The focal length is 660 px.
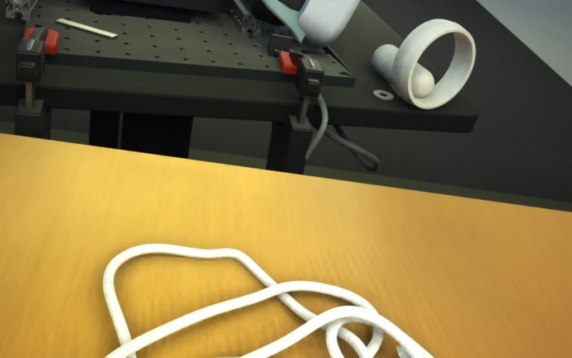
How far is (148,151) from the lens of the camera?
28.31 inches

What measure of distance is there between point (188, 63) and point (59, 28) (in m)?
0.124

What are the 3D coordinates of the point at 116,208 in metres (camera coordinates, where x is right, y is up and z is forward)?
(-0.114, -0.020, 0.448)

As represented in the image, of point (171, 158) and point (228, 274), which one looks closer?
point (228, 274)

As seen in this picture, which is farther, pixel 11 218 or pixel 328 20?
pixel 328 20

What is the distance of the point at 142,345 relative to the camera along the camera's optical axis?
322 millimetres

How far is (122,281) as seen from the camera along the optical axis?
0.387 metres

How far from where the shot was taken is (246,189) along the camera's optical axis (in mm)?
502

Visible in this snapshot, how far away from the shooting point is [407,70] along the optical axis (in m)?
0.591

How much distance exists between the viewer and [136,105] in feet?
1.799

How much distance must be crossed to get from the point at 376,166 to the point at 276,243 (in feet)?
0.652

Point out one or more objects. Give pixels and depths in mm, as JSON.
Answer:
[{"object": "controller", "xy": [418, 83], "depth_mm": 626}, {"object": "white string", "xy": [266, 278], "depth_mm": 407}]

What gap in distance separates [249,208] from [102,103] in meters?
0.160

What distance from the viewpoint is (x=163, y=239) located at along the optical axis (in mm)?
429

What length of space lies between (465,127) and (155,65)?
301 millimetres

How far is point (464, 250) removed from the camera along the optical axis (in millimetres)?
492

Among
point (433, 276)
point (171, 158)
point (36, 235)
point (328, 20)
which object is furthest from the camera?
point (328, 20)

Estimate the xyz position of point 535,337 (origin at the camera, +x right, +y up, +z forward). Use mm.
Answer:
(158, -100, 421)
